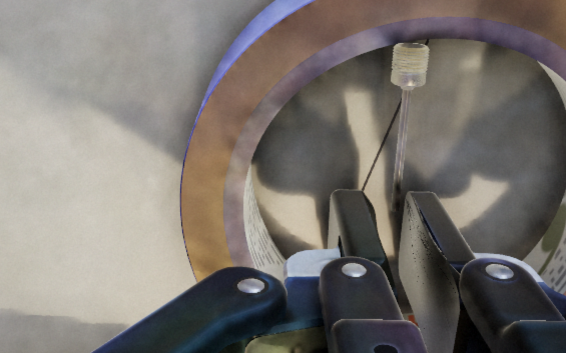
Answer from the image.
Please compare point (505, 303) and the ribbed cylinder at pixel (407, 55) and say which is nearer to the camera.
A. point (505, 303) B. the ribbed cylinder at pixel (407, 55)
A. point (505, 303)
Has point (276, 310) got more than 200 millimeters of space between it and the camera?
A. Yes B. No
B. No
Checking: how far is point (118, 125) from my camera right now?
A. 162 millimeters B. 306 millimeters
A. 162 millimeters
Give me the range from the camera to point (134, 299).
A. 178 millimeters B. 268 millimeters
A. 178 millimeters
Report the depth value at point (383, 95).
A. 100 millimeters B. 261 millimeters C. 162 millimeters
C. 162 millimeters
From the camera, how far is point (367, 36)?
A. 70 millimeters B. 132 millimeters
B. 132 millimeters
